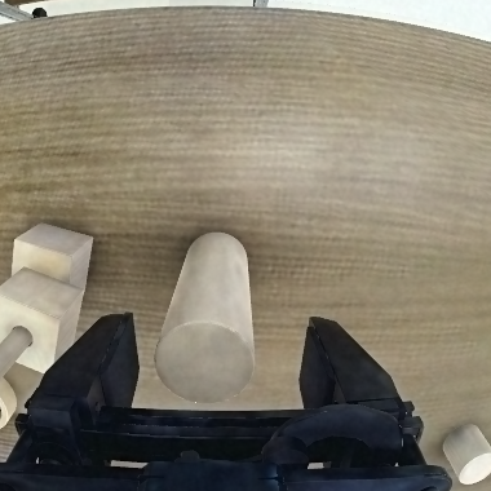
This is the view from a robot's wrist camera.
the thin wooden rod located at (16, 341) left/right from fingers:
7.7 centimeters to the left.
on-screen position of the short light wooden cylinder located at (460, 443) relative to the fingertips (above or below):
Below.
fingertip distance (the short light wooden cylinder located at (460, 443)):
20.3 centimeters.
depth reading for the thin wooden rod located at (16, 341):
14.2 centimeters.
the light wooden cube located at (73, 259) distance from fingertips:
7.9 centimeters.
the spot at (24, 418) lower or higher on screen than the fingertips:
Lower.
